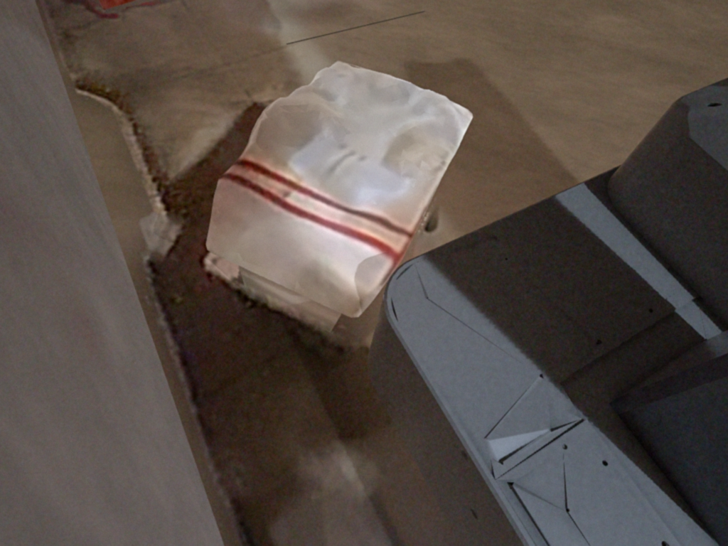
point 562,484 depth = 323 mm
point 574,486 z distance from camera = 322 mm
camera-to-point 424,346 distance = 366 mm
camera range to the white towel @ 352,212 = 482 mm
